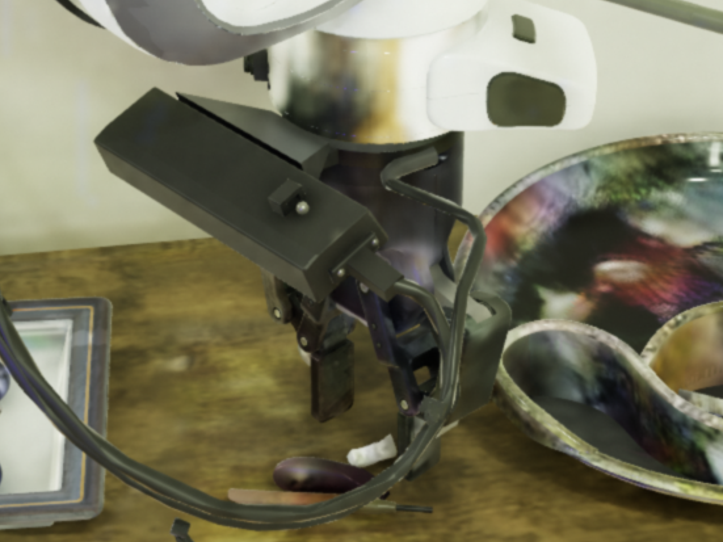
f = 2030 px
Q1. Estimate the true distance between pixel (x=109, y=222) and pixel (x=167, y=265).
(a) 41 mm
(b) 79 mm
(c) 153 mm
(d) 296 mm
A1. (a) 41 mm

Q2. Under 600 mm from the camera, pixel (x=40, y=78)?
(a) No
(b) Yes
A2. (a) No

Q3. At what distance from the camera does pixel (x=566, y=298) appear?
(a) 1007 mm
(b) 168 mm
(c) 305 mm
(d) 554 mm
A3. (a) 1007 mm

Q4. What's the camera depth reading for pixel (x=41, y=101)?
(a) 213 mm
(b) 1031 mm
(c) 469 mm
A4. (b) 1031 mm

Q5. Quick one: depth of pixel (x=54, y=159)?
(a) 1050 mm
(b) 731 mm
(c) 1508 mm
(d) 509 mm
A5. (a) 1050 mm

